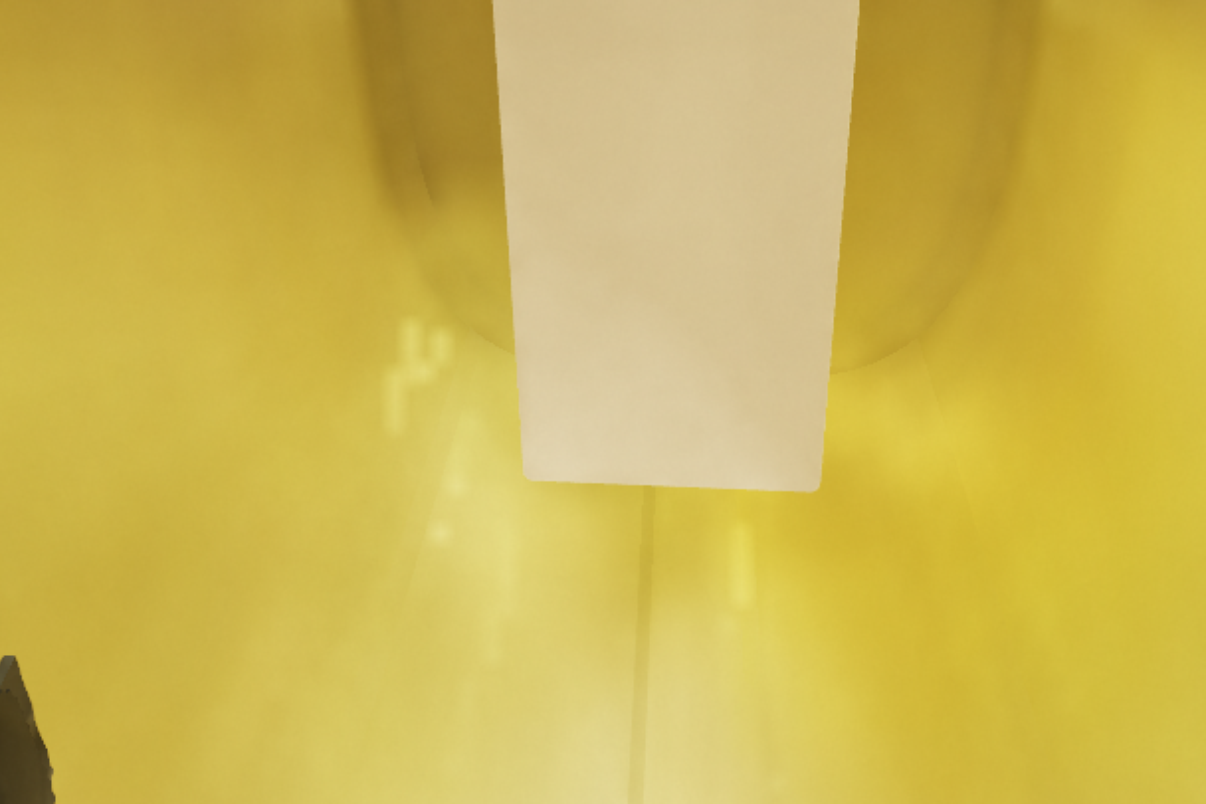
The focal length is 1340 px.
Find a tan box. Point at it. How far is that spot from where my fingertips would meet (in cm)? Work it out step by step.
Where the fingertips would meet: at (645, 752), depth ~ 9.1 cm
Tan box: at (666, 212), depth ~ 22.6 cm
Ahead = object depth - fingertip depth = 22.6 - 9.1 = 13.5 cm
Right of the fingertips ~ 0.0 cm
Down from the fingertips ~ -6.3 cm
Total distance = sqrt(ahead**2 + right**2 + down**2) = sqrt(13.5**2 + 0.0**2 + (-6.3)**2) = 14.9 cm
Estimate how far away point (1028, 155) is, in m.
0.354
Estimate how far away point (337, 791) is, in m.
0.272
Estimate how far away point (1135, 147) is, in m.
0.280
